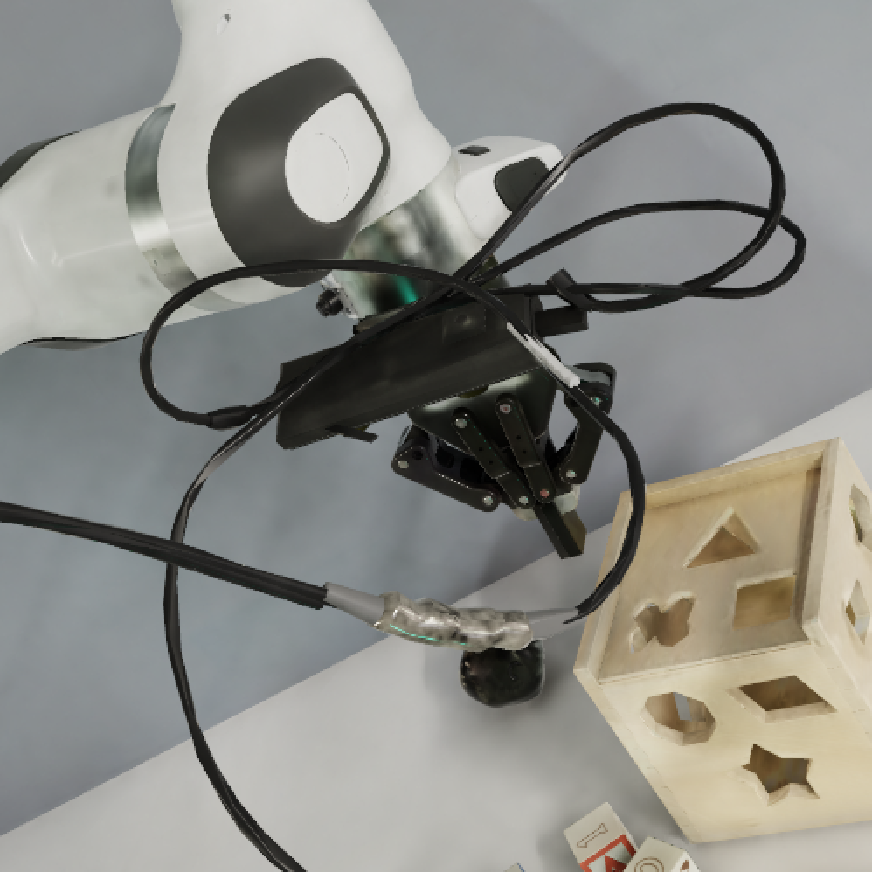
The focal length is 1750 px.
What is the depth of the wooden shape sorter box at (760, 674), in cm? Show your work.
Real span: about 19.8 cm
Edges: (732, 463), (782, 831)
Apparent span = sqrt((782 - 732)^2 + (831 - 463)^2) = 371 px
Depth = focal length * real span / apparent span = 1750 * 19.8 / 371 = 93.4 cm
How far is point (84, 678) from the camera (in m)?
1.28
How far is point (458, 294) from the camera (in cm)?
79.4
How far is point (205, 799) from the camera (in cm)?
124.0
